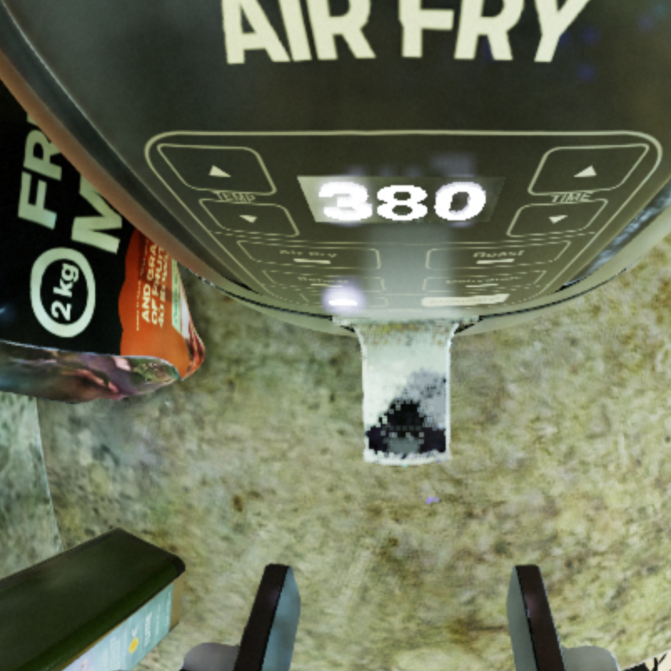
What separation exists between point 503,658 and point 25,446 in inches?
16.49

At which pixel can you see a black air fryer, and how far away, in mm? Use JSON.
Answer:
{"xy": [573, 24], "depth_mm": 28}

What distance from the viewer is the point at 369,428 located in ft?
0.513

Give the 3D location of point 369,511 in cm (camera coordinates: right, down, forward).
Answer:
(2.1, 12.6, 31.4)

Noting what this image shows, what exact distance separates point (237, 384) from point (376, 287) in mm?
246

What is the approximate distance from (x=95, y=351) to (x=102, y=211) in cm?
7.2

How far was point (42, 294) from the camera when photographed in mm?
183

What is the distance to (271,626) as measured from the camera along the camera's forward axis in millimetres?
95

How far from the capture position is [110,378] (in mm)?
314

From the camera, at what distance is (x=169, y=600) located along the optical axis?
30.1 cm

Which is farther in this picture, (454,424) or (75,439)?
(75,439)

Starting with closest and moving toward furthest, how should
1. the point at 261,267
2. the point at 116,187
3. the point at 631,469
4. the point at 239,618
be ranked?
the point at 116,187 < the point at 261,267 < the point at 631,469 < the point at 239,618

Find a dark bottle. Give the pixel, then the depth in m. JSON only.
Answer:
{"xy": [121, 613], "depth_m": 0.235}

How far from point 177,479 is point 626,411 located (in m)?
0.339

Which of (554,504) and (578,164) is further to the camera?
(554,504)

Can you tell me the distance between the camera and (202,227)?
0.271 ft

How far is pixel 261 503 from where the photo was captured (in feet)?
1.069

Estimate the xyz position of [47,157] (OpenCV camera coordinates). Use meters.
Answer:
(-0.144, -0.077, 0.184)

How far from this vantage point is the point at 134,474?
13.50 inches
